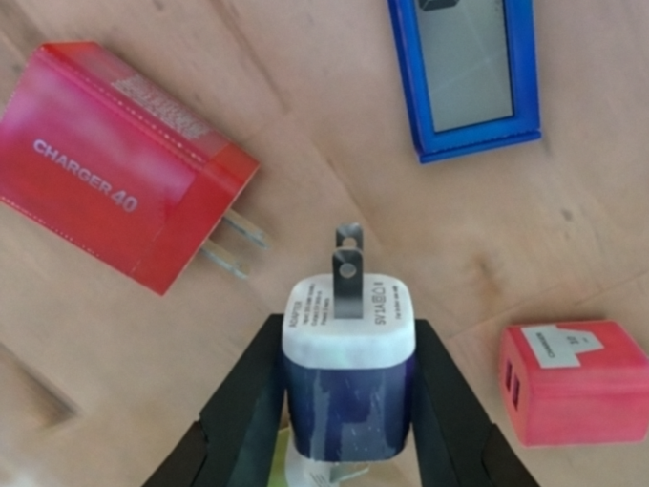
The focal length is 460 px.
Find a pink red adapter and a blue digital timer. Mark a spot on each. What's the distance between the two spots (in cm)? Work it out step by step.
Pink red adapter: at (562, 383), depth ~ 13.6 cm
Blue digital timer: at (442, 19), depth ~ 11.3 cm
Gap across the image ~ 10.6 cm
Depth gap = 13.6 - 11.3 = 2.3 cm
Distance = sqrt(gap across the image**2 + depth gap**2) = sqrt(10.6**2 + 2.3**2) = 10.8 cm
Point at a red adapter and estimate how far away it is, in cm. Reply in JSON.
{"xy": [92, 120], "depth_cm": 10.9}
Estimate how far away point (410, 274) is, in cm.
15.7
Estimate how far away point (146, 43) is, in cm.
12.7
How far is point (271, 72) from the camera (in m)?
0.131
